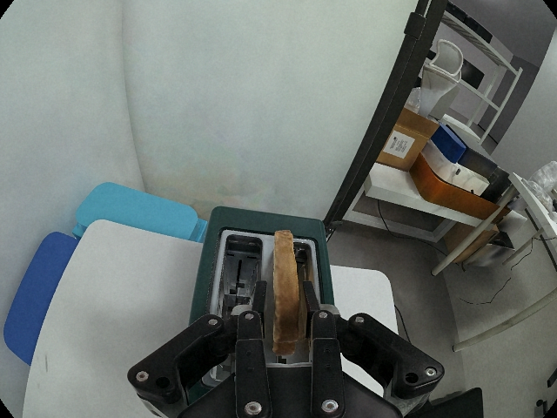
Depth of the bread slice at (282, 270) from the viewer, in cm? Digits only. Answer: 15.2
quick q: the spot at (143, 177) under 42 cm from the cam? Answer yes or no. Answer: no
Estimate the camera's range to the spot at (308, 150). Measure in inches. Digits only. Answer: 27.0
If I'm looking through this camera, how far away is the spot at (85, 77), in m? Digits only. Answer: 0.357
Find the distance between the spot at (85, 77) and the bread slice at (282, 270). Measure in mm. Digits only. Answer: 620
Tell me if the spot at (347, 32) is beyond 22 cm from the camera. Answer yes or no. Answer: yes
